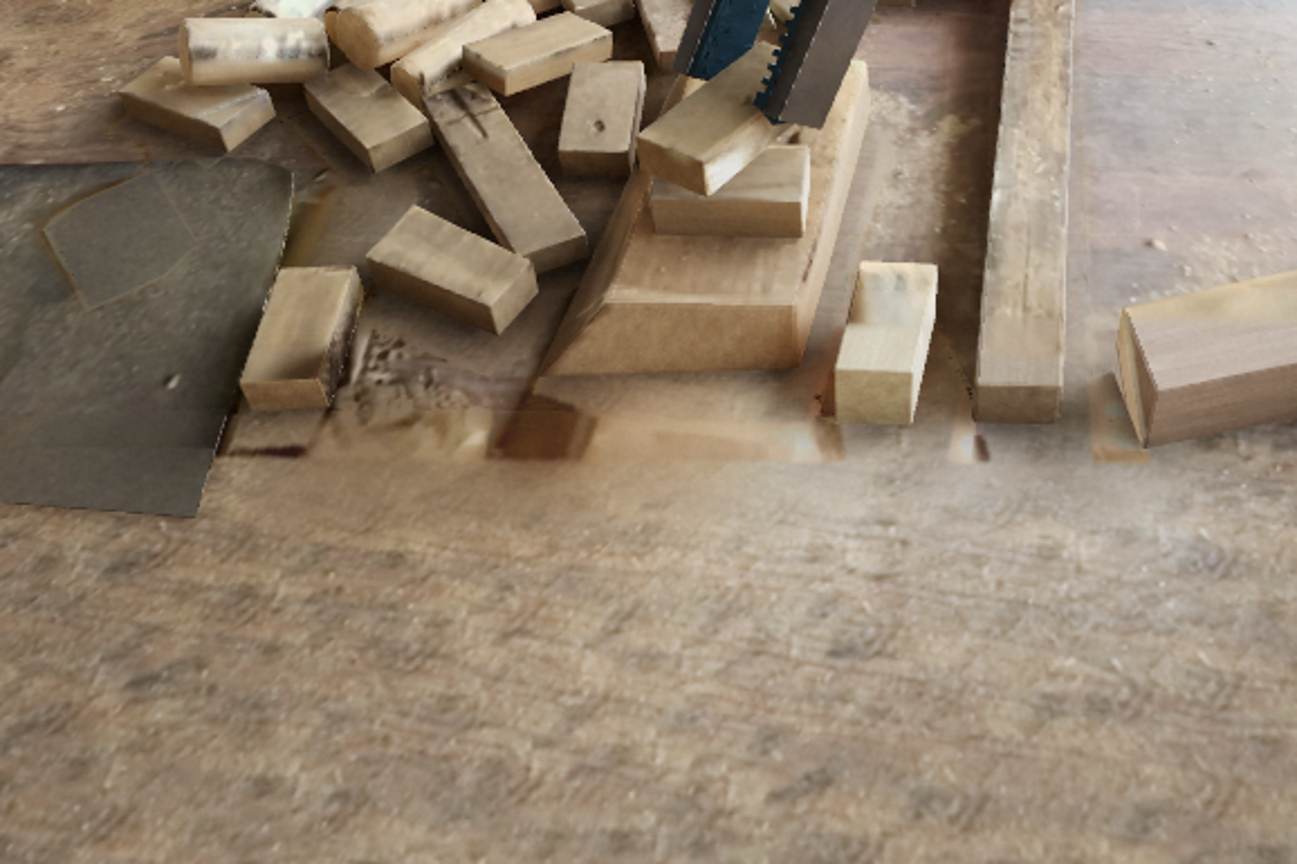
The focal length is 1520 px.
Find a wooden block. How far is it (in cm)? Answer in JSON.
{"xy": [1163, 378], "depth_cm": 38.2}
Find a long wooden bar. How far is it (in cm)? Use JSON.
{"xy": [1035, 68], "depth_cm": 48.4}
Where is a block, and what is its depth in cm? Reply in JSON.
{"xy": [606, 117], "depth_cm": 49.1}
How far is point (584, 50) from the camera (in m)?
0.52
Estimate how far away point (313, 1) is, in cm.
53.9
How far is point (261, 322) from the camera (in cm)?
43.5
